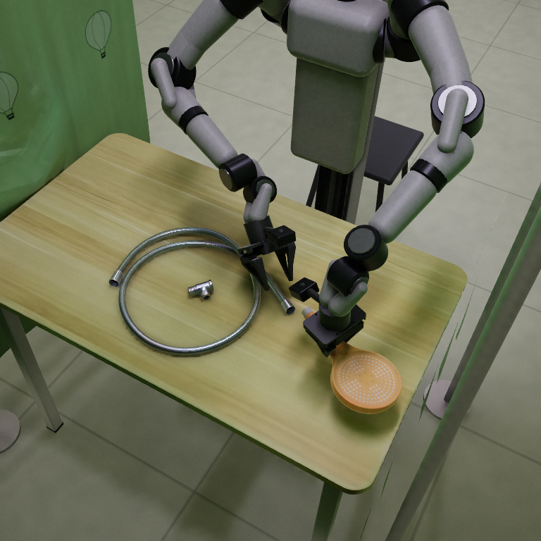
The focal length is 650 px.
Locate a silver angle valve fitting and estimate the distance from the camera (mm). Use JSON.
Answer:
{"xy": [200, 288], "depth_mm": 1396}

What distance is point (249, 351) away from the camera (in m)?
1.317

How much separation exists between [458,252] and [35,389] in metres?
1.640

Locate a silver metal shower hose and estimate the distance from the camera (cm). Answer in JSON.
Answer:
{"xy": [134, 268], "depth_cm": 143.7}

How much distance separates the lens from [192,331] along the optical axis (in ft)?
4.413

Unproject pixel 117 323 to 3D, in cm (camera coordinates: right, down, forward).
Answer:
(-32.1, 11.1, 135.2)

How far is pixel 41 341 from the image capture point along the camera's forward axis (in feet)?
7.239

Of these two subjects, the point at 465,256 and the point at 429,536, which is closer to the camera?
the point at 429,536

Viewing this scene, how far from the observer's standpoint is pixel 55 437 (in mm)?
1973

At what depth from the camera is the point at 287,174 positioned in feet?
9.325

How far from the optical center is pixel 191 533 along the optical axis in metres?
1.795

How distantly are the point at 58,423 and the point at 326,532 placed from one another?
0.954 metres

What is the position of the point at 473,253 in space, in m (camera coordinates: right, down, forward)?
(0.802, -0.068, 2.557)

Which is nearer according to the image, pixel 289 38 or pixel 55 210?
pixel 289 38

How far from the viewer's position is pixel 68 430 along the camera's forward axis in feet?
6.529

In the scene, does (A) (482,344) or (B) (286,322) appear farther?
(B) (286,322)

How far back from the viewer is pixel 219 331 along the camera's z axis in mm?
1347

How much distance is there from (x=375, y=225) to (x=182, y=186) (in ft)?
2.349

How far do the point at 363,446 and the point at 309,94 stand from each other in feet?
2.530
